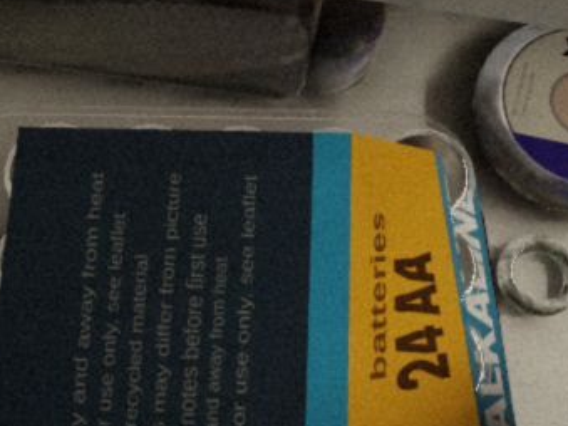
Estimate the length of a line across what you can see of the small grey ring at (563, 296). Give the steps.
Real span ≈ 1.6 cm
Opposite edges: (511, 242), (566, 308)
Span in pixels = √((566 - 511)² + (308 - 242)²) = 86 px
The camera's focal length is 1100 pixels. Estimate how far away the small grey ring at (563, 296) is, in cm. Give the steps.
Distance from the camera = focal length × real span / span in pixels = 1100 × 1.6 / 86 = 20.5 cm
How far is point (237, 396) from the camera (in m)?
0.154
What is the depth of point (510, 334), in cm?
21.1
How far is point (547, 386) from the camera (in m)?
0.207
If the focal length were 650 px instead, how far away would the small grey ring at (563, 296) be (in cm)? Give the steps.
Distance from the camera = focal length × real span / span in pixels = 650 × 1.6 / 86 = 12.1 cm
